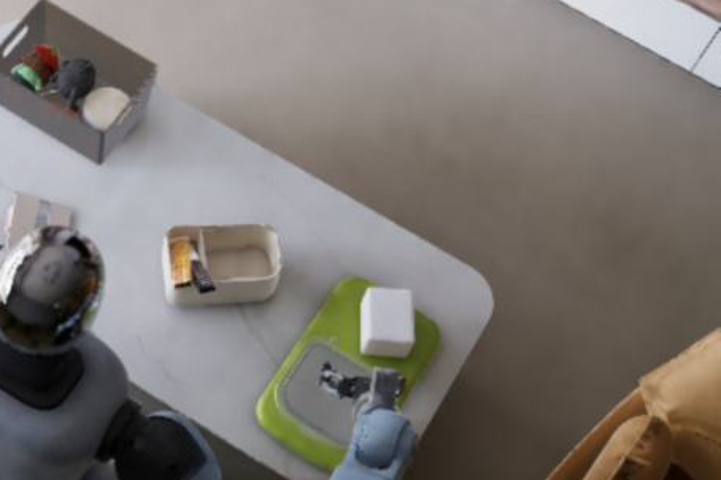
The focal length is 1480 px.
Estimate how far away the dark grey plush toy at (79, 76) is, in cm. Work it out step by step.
Actual size: about 8.8 cm
Endpoints: (62, 96), (91, 63)
Size in the image = sqrt((91 - 62)^2 + (96 - 63)^2) = 44 px
Depth = focal length * actual size / size in the image = 1480 * 8.8 / 44 = 296.0 cm
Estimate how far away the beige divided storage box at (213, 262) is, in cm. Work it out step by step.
Actual size: about 22.7 cm
Endpoints: (163, 266), (282, 258)
Size in the image = sqrt((282 - 163)^2 + (266 - 258)^2) = 119 px
Depth = focal length * actual size / size in the image = 1480 * 22.7 / 119 = 282.3 cm
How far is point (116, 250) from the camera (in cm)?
289.2
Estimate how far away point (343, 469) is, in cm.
227.4
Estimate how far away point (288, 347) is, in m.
2.834
